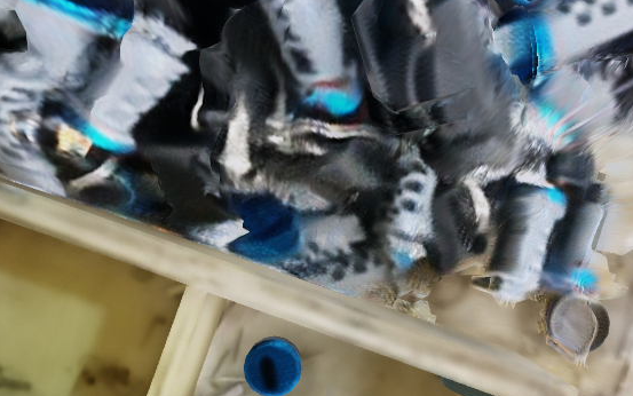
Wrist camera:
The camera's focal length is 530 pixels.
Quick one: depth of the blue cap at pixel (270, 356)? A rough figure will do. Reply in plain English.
Around 14 centimetres.
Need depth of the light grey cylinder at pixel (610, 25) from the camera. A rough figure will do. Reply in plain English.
Its depth is about 10 centimetres.
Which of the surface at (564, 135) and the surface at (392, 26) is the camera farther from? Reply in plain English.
I'd go with the surface at (564, 135).
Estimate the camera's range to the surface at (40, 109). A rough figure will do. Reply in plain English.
11 centimetres or so.
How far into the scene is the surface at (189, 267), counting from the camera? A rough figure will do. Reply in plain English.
12 centimetres from the camera.
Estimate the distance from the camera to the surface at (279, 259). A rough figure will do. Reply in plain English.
It's 13 centimetres away.
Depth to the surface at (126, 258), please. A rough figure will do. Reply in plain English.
About 12 centimetres from the camera.
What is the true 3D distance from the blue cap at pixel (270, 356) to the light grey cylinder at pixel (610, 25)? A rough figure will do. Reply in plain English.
11 centimetres
